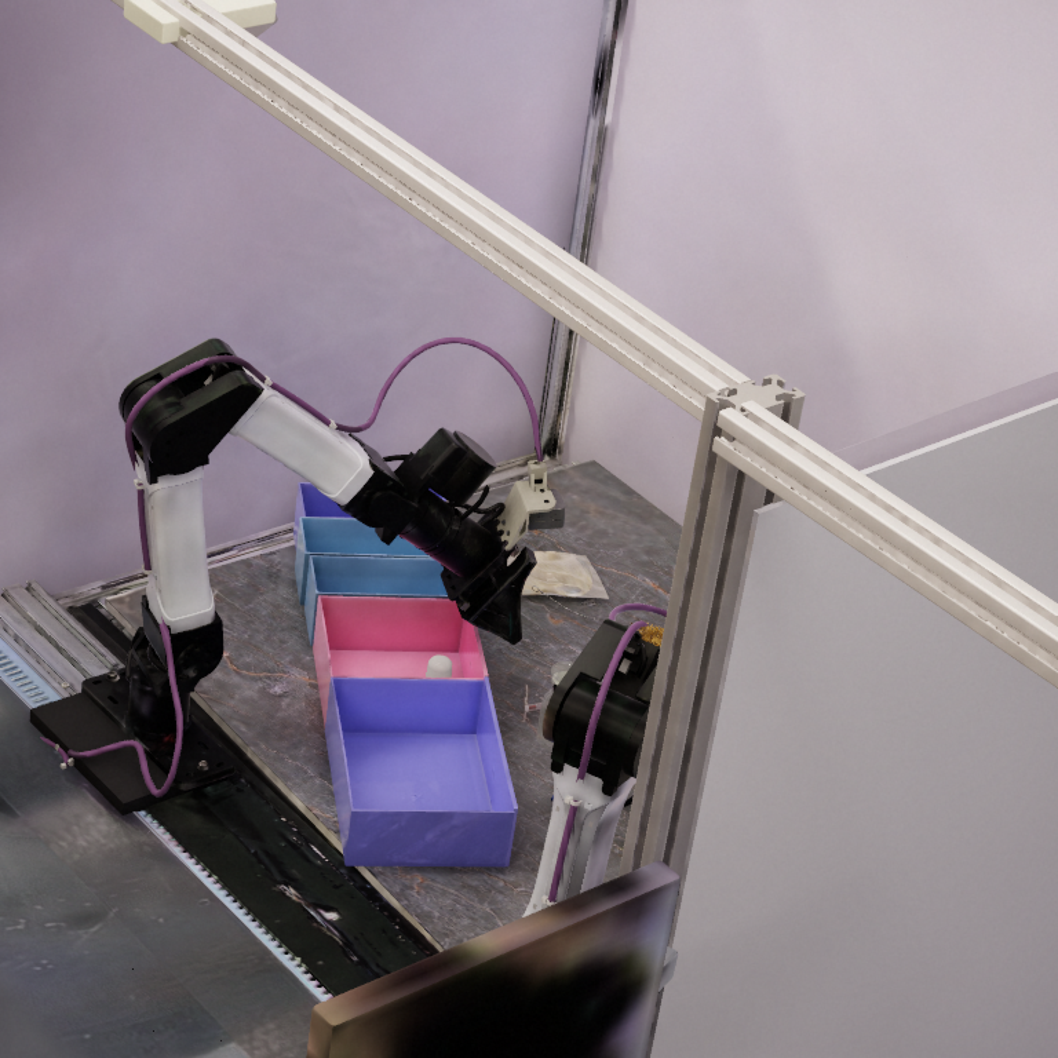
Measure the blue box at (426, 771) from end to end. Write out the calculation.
Actual size ≈ 18.7 cm
Endpoints: (330, 772), (509, 771)
Size in pixels = √((509 - 330)² + (772 - 771)²) = 179 px
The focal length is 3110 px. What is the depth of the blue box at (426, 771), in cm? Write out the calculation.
Distance from the camera = focal length · actual size / size in pixels = 3110 · 18.7 / 179 = 324.9 cm
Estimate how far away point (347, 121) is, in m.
2.221
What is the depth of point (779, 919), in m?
2.268
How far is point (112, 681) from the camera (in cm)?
326.6
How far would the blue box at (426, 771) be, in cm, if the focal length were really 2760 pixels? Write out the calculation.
Distance from the camera = focal length · actual size / size in pixels = 2760 · 18.7 / 179 = 288.3 cm
